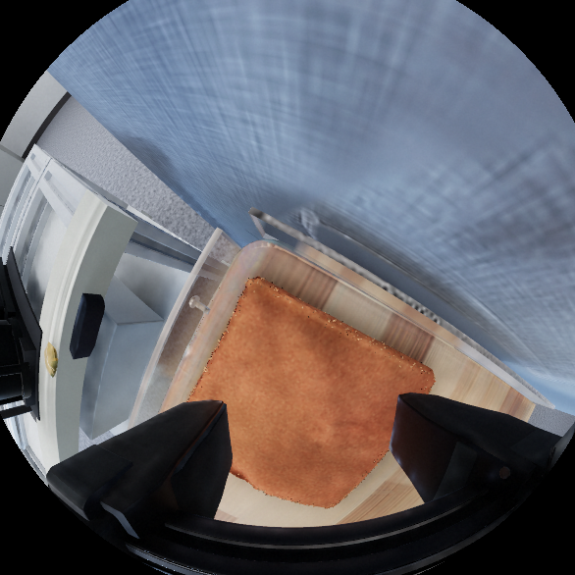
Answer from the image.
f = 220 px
1. What's the depth to the orange towel located at [337, 390]?
86 mm
2. How far is the surface at [91, 147] to the orange towel located at [337, 390]?
1645 mm
3. The surface at [144, 173] or the surface at [327, 338]: which one is nearer the camera?
the surface at [327, 338]
